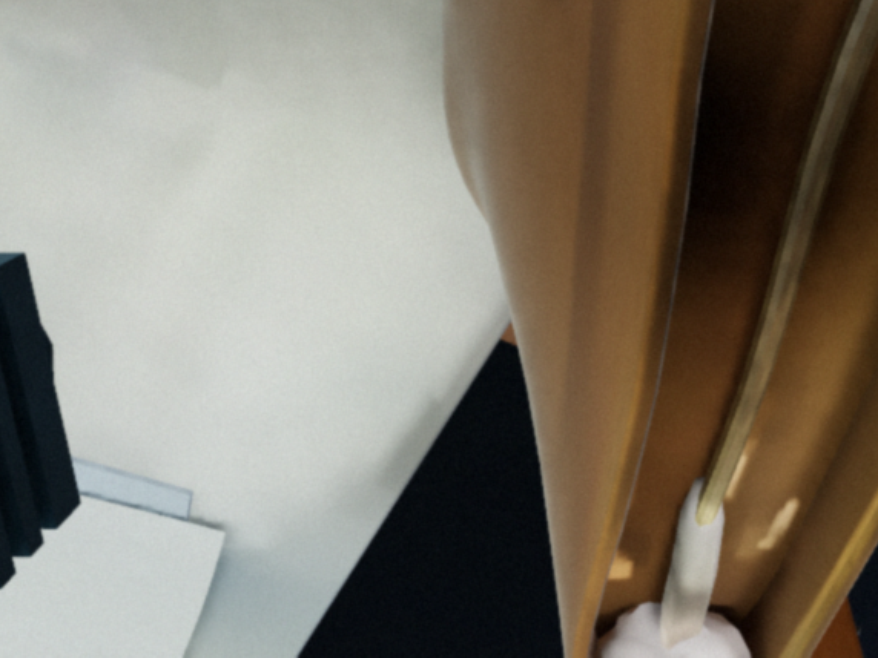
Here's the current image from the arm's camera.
Q1. What is the fingertip distance to pixel (39, 34)? Roughly is fine. Use a full sentence.
A1. The distance from the fingertips to pixel (39, 34) is 42 cm.

Q2. Project the fingertip-to-pixel (418, 315) vector onto the approach axis: how long is it? Roughly is fine. Use a full sentence.
A2. Along where the gripper points, the separation between its tips and pixel (418, 315) is 38 cm.

Q3. Operator question: is pixel (418, 315) on the right of the gripper? (yes/no)
A3. No.

